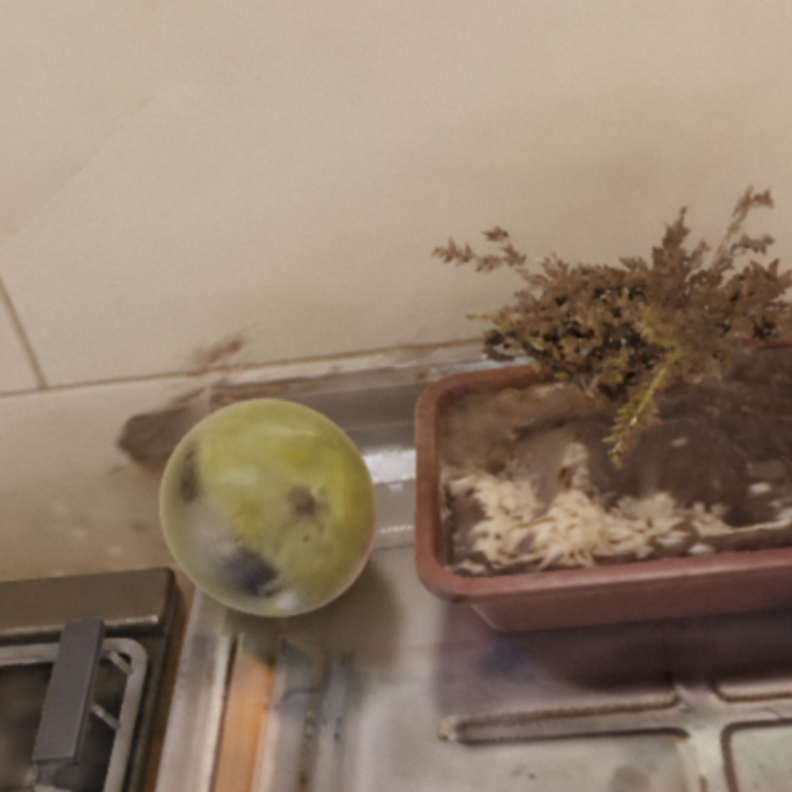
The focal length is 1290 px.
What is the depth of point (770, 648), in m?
0.591
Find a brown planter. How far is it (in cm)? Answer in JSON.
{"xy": [521, 475], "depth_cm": 64.9}
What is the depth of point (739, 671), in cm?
58.4
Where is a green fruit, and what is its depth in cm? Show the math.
Pixel: (251, 540)
Edges: (191, 429), (348, 586)
Span in the image = sqrt((348 - 191)^2 + (586 - 429)^2) = 222 px
Actual span: about 11.0 cm
Distance = focal length * actual span / span in the image = 1290 * 11.0 / 222 = 63.9 cm
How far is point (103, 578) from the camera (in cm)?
75.7
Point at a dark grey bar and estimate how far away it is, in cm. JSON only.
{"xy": [69, 713], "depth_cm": 64.9}
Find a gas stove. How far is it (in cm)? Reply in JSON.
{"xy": [133, 650], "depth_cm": 71.0}
